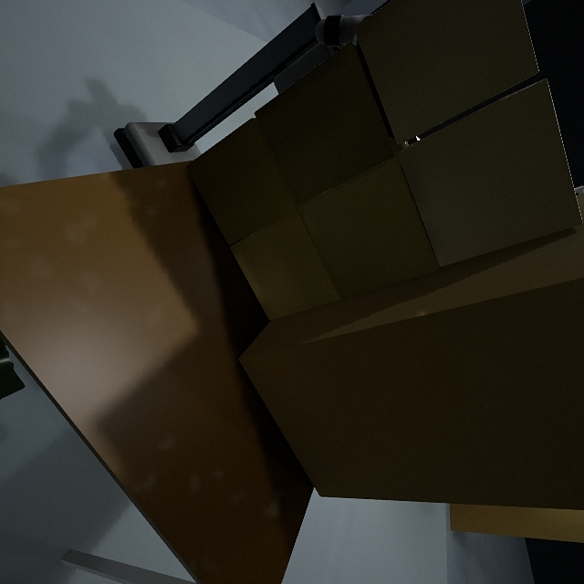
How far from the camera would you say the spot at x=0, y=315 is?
0.48m.
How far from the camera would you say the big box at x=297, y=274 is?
0.91m.
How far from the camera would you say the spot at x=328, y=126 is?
0.73m.
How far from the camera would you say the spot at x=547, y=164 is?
0.60m.
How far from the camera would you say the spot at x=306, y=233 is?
0.84m.
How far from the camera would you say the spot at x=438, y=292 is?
0.67m.
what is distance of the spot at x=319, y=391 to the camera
0.79m.
